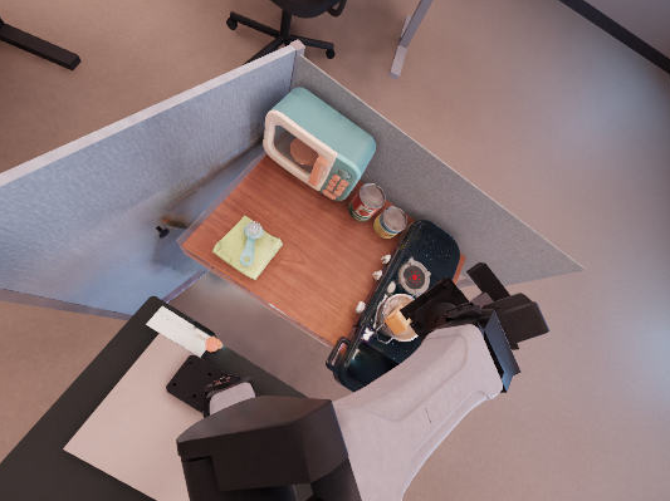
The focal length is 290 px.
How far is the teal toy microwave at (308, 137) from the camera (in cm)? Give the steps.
True size ≈ 22.4 cm
Endpoints: (269, 110), (360, 175)
Size in the image = √((360 - 269)² + (175 - 110)²) = 112 px
Depth = focal length · true size / size in the image = 290 · 22.4 / 112 = 58.0 cm
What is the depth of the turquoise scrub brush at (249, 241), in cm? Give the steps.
True size ≈ 10.0 cm
Endpoints: (241, 264), (256, 222)
Size in the image = √((256 - 241)² + (264 - 222)²) = 45 px
Depth = focal length · true size / size in the image = 290 · 10.0 / 45 = 64.4 cm
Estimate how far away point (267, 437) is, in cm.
14.8
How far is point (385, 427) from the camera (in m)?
0.172
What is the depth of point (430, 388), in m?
0.209
